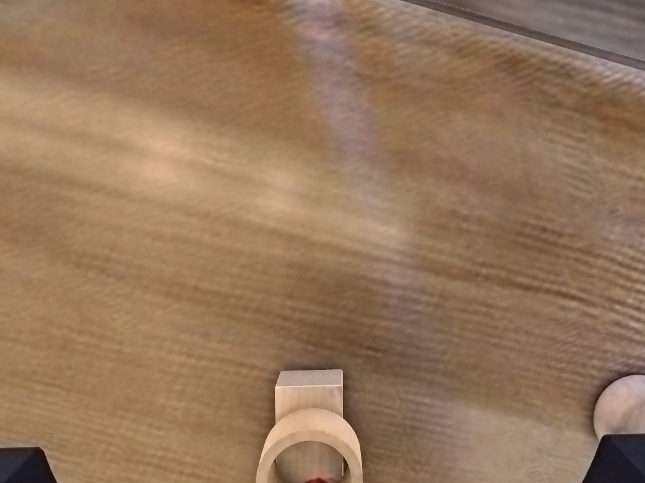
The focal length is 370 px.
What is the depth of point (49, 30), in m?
0.168
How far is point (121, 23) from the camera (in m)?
0.169
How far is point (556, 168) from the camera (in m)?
0.176
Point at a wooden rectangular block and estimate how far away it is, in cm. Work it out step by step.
Pixel: (318, 383)
Edges: (274, 397), (342, 395)
Apparent span = √((342 − 274)² + (397 − 395)²) = 68 px
Real span ≈ 2.9 cm
Depth = focal length × real span ÷ apparent span = 370 × 2.9 ÷ 68 = 15.8 cm
